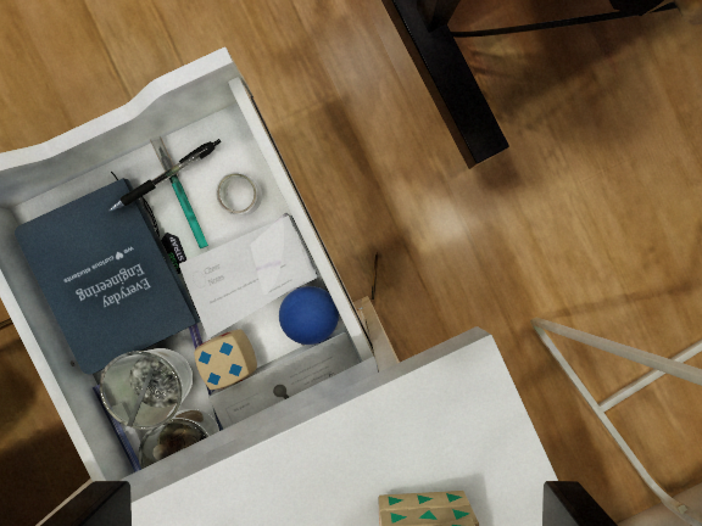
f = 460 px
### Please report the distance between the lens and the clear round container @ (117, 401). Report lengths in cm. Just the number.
50.3

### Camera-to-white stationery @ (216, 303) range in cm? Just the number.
51.7

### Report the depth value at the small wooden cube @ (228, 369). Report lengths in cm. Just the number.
49.3

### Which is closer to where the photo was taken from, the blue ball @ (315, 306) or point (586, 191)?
blue ball @ (315, 306)

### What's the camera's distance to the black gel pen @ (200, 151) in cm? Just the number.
53.0

